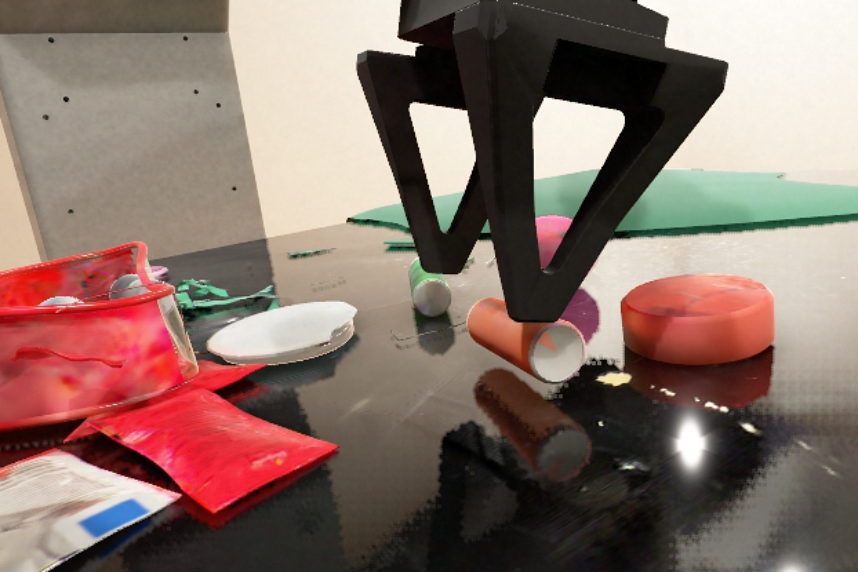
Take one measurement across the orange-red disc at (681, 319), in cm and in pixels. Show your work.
Real span: about 5.0 cm
Opposite edges: (622, 319), (775, 319)
Apparent span = 775 - 622 = 153 px
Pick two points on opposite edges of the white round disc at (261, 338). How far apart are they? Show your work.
Real span: about 5.8 cm
Opposite edges: (207, 348), (352, 323)
Apparent span = sqrt((352 - 207)^2 + (348 - 323)^2) = 147 px
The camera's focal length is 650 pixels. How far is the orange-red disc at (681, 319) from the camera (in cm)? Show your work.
Depth = focal length * real span / apparent span = 650 * 5.0 / 153 = 21.2 cm
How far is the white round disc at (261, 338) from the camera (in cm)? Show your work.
Depth = focal length * real span / apparent span = 650 * 5.8 / 147 = 25.6 cm
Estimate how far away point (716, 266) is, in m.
0.330
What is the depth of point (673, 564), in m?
0.125
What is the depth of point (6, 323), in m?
0.198
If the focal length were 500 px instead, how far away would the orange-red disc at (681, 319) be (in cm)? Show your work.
Depth = focal length * real span / apparent span = 500 * 5.0 / 153 = 16.3 cm
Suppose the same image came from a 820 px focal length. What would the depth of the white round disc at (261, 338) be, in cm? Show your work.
Depth = focal length * real span / apparent span = 820 * 5.8 / 147 = 32.4 cm
